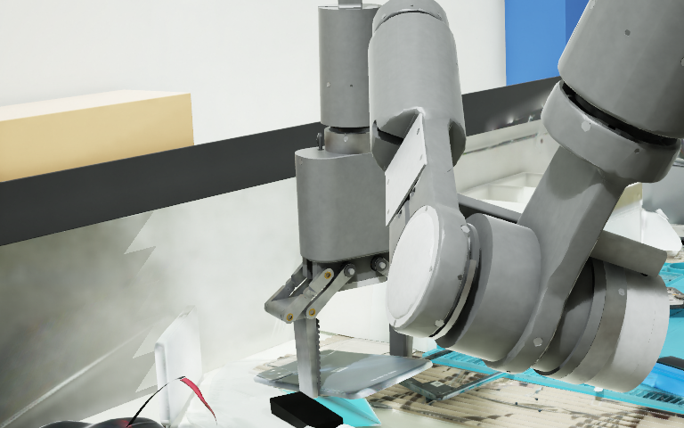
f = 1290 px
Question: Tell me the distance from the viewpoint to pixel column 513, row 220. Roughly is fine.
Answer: 0.75 meters

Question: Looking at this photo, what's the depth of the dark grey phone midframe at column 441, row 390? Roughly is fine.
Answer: 1.13 meters

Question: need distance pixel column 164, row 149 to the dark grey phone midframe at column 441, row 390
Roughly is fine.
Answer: 0.32 meters

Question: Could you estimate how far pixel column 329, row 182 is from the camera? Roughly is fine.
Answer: 0.96 meters

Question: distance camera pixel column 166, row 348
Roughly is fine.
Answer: 1.08 meters

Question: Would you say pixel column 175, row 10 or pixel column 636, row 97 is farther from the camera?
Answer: pixel column 175, row 10

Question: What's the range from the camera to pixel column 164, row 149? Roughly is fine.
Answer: 1.07 meters

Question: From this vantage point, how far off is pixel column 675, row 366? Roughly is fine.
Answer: 1.17 meters

